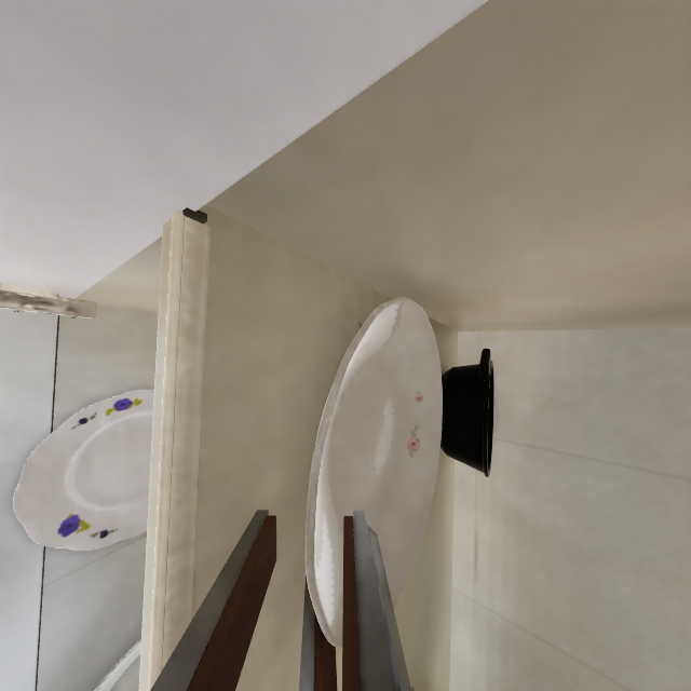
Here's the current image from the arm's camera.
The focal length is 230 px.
The point at [141, 424] is at a depth of 34.1 centimeters.
Measured from the camera, the black pot at [468, 415] is 30.5 centimeters away.
Along the camera's viewing axis, the point at [77, 531] is 27.7 centimeters out.
The depth of the point at [376, 502] is 17.1 centimeters.
